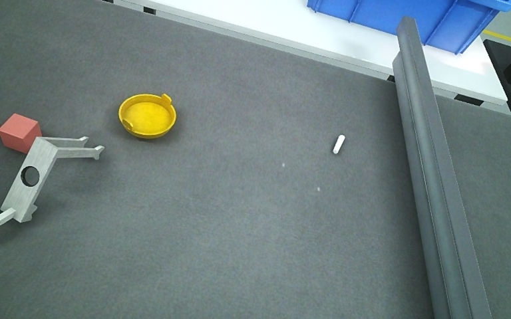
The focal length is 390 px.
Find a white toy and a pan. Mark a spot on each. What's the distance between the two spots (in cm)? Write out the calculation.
White toy: at (47, 151), depth ~ 47.9 cm
Pan: at (145, 113), depth ~ 64.0 cm
Gap in the image plane ~ 9.8 cm
Depth gap = 64.0 - 47.9 = 16.1 cm
Straight-line distance = sqrt(gap in the image plane**2 + depth gap**2) = sqrt(9.8**2 + 16.1**2) = 18.8 cm
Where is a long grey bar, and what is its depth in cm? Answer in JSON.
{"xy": [447, 207], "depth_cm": 58.4}
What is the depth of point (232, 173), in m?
0.628
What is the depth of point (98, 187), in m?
0.560
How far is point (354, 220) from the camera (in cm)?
63.0
